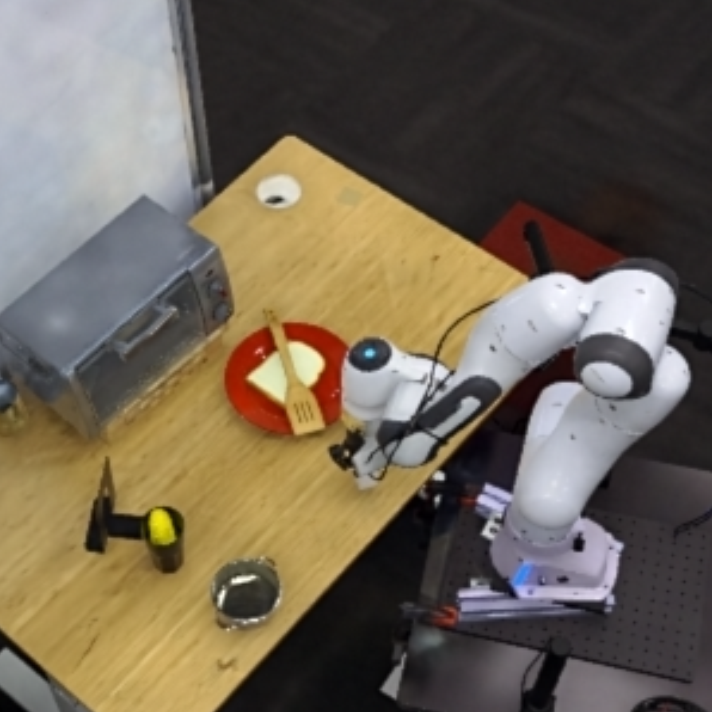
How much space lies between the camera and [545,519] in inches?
83.27

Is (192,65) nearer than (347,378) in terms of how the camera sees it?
No

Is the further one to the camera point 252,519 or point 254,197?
point 254,197

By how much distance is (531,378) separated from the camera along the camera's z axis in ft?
12.061

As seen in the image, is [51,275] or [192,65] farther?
[192,65]

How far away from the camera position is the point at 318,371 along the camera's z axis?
263.1cm

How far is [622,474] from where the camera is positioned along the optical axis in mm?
2652

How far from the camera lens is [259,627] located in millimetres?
2317

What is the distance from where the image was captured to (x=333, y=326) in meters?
2.722

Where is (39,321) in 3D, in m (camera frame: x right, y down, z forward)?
(-0.558, -0.063, 2.401)

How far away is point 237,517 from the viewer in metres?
2.461

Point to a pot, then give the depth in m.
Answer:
[230,591], 2.371 m

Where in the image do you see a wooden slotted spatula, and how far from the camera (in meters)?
(295, 404), 2.579 meters

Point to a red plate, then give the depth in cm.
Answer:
(254,350), 266.2 cm

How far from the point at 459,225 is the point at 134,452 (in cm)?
170.3

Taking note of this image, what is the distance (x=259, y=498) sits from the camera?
2.486 metres

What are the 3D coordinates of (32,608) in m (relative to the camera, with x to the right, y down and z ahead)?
(-0.569, 0.441, 2.344)

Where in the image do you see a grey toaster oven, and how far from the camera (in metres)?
[130,299], 2.434 metres

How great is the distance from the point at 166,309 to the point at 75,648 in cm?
61.5

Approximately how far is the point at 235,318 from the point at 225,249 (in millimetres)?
179

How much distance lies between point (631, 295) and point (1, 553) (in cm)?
120.4
